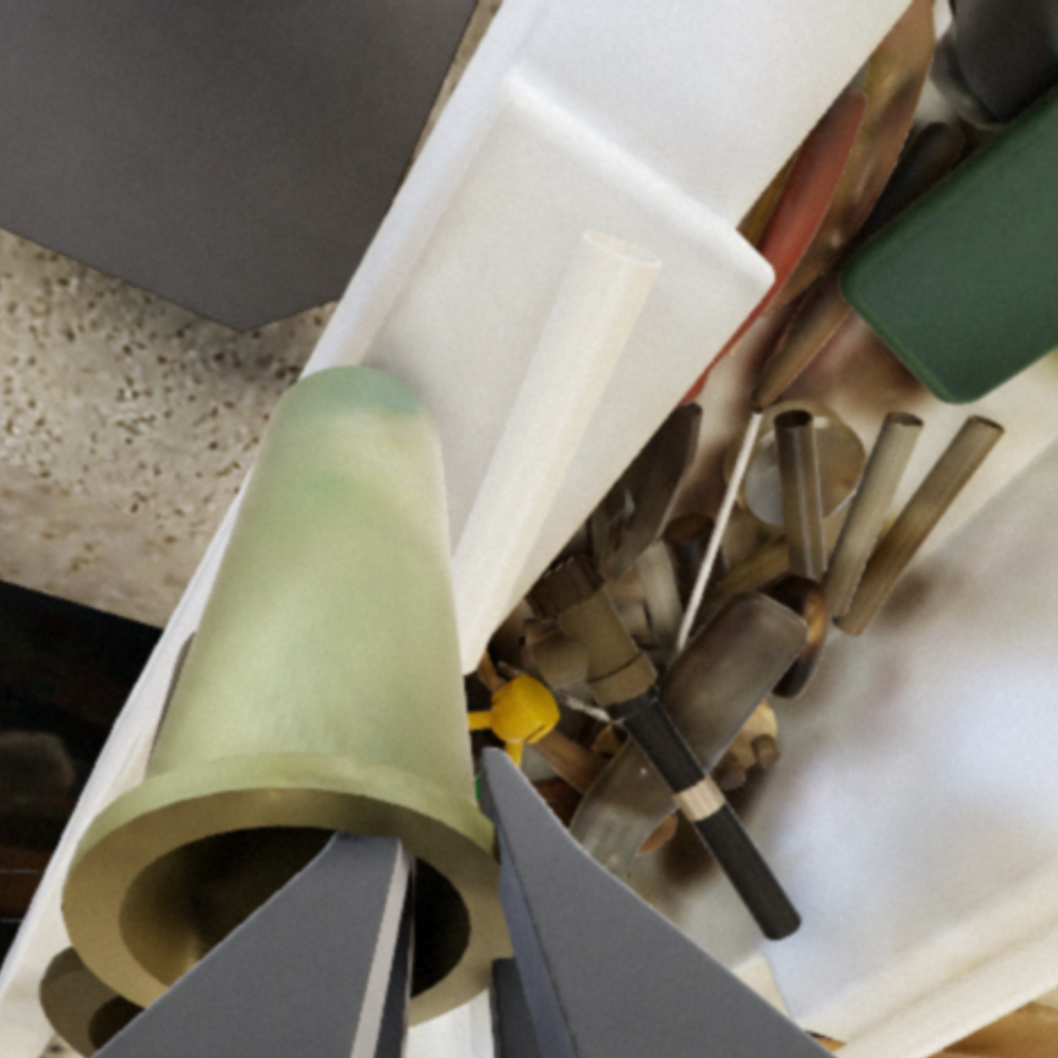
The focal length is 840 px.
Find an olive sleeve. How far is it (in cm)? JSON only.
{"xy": [306, 687], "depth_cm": 9.9}
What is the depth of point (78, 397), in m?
0.906
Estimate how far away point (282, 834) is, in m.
0.129
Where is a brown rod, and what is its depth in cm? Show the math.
Location: (929, 504)
Endpoints: (840, 630), (989, 419)
Size in the image = sqrt((989 - 840)^2 + (630 - 419)^2) = 258 px
Actual size: about 11.5 cm
Depth = focal length * actual size / size in the image = 840 * 11.5 / 258 = 37.4 cm
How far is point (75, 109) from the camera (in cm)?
53.2
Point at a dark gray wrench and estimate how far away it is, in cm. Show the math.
Location: (762, 628)
Endpoints: (686, 644), (763, 701)
Size in the image = sqrt((763 - 686)^2 + (701 - 644)^2) = 96 px
Actual size: about 4.1 cm
Depth = focal length * actual size / size in the image = 840 * 4.1 / 96 = 35.9 cm
